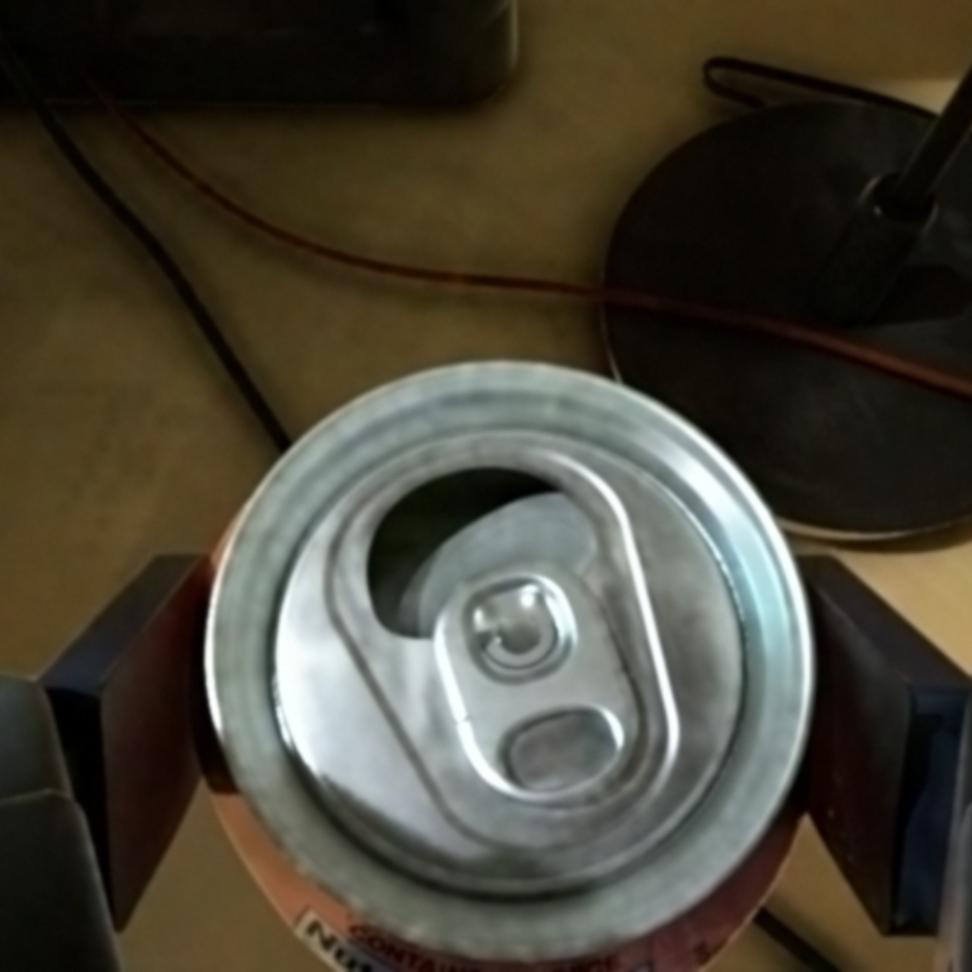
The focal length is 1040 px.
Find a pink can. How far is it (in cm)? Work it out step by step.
Position in the image: (512, 659)
Edge pixels: (190, 666), (815, 666)
Apparent size = 815 - 190 = 625 px
Actual size ~ 5.5 cm
Distance = focal length * actual size / apparent size = 1040 * 5.5 / 625 = 9.2 cm
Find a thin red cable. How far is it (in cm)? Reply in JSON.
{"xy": [843, 348], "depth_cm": 25.5}
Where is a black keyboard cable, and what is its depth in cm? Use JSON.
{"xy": [35, 105], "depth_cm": 28.2}
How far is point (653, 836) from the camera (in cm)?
9.0
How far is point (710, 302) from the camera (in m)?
0.27
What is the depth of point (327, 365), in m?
0.28
